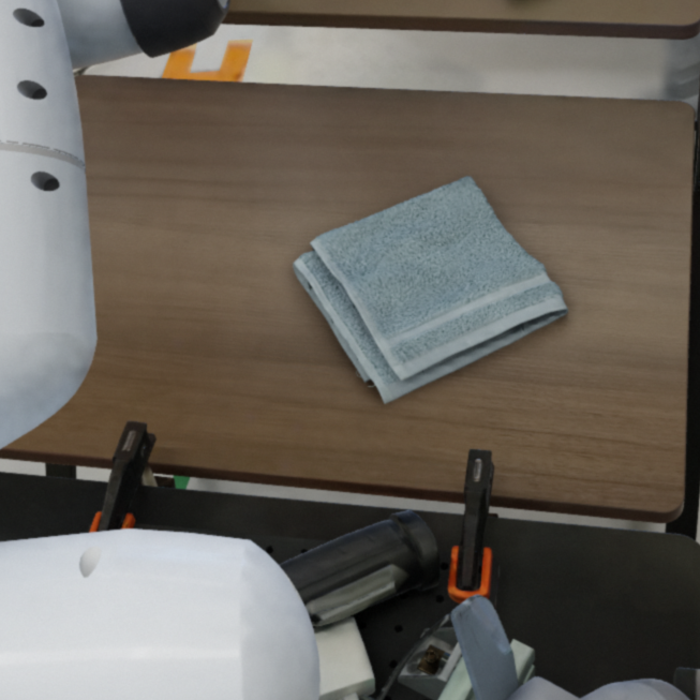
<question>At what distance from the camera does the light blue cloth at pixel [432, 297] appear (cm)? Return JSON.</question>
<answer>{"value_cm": 111.6}</answer>
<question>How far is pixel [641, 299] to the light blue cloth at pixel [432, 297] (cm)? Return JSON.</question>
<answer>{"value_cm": 17.3}</answer>
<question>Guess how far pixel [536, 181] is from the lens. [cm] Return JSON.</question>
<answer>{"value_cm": 120.8}</answer>
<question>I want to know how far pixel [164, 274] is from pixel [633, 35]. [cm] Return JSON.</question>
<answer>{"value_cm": 45.8}</answer>
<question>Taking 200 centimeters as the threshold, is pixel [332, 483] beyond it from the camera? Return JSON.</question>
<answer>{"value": false}</answer>
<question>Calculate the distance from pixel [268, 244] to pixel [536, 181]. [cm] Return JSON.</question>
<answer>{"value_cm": 24.9}</answer>
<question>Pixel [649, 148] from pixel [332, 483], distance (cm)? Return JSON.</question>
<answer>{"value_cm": 44.4}</answer>
